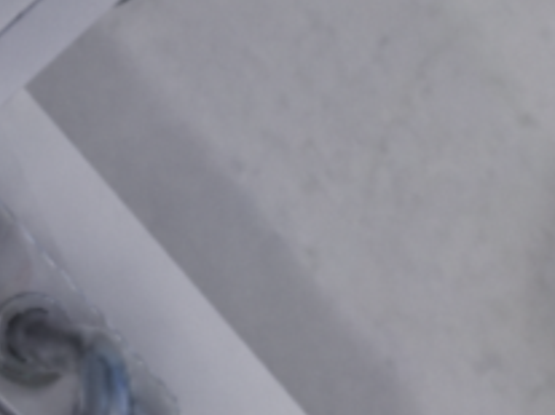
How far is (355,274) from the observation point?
1.337 m

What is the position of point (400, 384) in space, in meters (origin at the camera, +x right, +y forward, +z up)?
(0.085, 1.351, -0.123)

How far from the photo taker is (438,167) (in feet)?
4.457

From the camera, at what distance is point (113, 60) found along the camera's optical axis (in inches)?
50.07

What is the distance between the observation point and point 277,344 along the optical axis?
4.321ft

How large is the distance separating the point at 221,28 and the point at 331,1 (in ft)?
0.268

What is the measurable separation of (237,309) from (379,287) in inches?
4.13

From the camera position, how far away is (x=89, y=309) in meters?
0.802

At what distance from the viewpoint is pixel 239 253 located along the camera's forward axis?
4.285 ft

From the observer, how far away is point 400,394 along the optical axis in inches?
53.20

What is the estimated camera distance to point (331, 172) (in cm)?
132.9

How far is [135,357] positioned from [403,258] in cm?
56.1

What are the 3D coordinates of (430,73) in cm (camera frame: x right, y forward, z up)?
(10.6, 135.5, 9.3)

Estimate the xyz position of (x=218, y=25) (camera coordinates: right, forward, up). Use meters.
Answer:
(-0.039, 1.298, 0.121)

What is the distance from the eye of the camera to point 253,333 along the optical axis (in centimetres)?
131.1
